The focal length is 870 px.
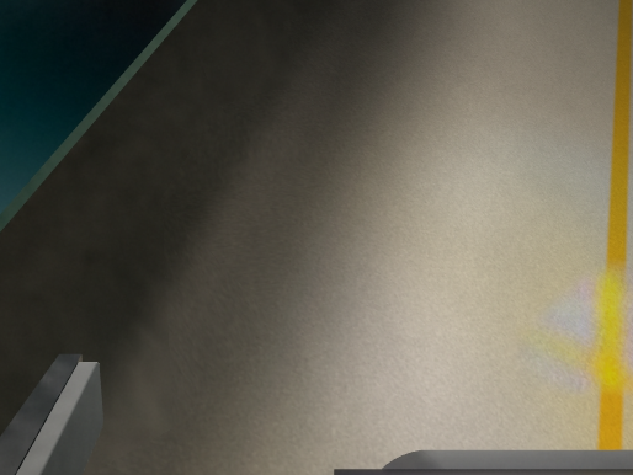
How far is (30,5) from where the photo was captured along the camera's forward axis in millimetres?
562

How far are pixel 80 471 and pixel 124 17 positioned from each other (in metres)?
0.515

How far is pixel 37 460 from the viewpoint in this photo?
0.109 metres

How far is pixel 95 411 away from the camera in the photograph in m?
0.134

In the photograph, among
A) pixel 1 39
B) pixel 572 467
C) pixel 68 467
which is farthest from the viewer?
pixel 1 39

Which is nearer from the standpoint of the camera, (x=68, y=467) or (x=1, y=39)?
(x=68, y=467)

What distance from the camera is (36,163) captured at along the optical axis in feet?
1.578

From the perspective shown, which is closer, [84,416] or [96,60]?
[84,416]

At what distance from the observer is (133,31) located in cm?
59.0

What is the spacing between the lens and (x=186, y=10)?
2.167 ft

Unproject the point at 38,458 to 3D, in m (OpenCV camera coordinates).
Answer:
(-0.035, 0.028, 0.109)

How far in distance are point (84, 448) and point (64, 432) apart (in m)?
0.012

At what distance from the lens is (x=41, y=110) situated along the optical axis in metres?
0.508

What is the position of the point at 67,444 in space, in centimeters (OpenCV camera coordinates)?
(-3.4, 2.8, 11.8)

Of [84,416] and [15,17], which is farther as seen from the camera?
[15,17]

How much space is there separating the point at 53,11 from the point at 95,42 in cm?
3.5

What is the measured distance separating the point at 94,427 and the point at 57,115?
40.9cm

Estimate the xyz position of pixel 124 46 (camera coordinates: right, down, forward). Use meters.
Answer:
(-0.128, -0.128, 0.576)

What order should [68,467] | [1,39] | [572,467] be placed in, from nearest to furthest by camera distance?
[572,467], [68,467], [1,39]

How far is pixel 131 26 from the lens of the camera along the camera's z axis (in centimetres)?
59.2

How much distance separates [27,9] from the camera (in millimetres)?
558

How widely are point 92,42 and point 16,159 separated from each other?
124mm

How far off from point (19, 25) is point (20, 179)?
0.131 metres
